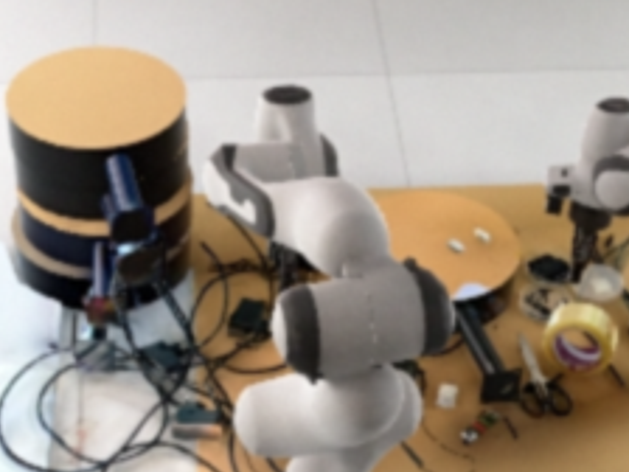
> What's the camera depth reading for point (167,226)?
3.14 metres
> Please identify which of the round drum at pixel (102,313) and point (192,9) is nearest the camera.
the round drum at pixel (102,313)
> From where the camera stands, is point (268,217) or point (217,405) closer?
point (268,217)
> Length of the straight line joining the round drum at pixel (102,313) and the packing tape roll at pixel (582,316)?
0.78 metres
